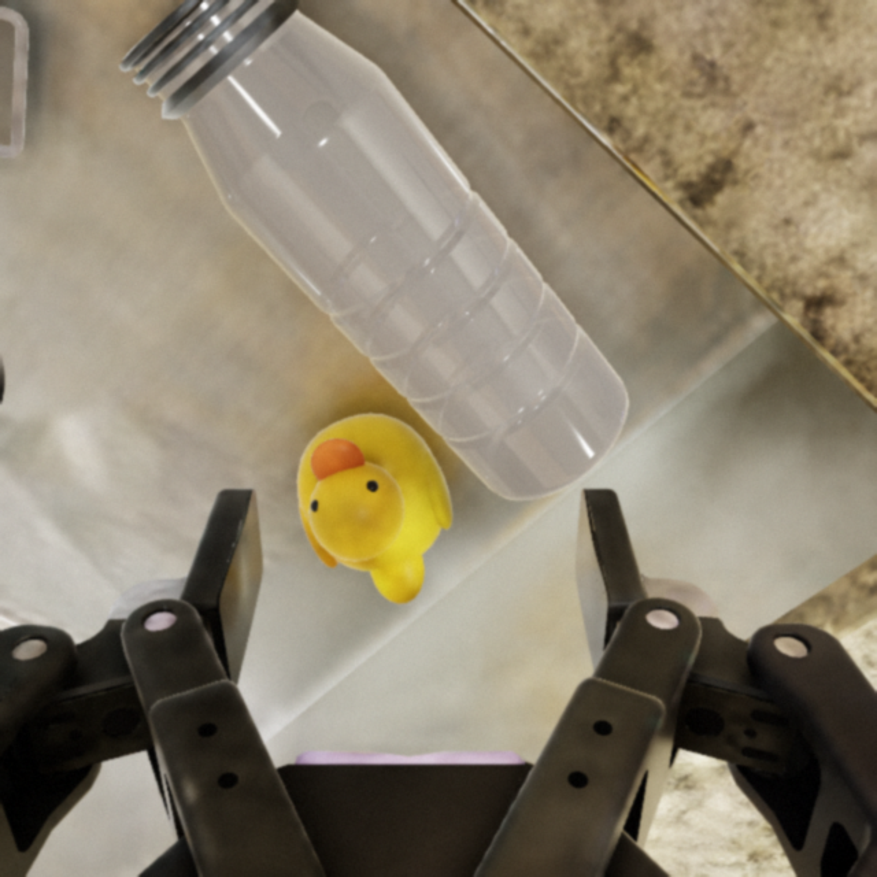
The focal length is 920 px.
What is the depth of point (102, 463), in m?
0.421
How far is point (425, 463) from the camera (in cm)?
38.6
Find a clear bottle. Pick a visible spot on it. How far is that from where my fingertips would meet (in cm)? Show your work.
Where the fingertips would meet: pixel (418, 511), depth ~ 19.4 cm
Clear bottle: pixel (474, 326), depth ~ 30.7 cm
Ahead = object depth - fingertip depth = 30.7 - 19.4 = 11.3 cm
Right of the fingertips ~ 1.6 cm
Down from the fingertips ~ -5.3 cm
Total distance = sqrt(ahead**2 + right**2 + down**2) = sqrt(11.3**2 + 1.6**2 + (-5.3)**2) = 12.6 cm
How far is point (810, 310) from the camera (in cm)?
20.1
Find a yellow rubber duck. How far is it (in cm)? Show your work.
Pixel: (404, 499)
Edges: (300, 463), (439, 533)
Apparent size = sqrt((439 - 300)**2 + (533 - 463)**2) = 156 px
True size ~ 6.7 cm
Distance = focal length * true size / apparent size = 920 * 6.7 / 156 = 39.5 cm
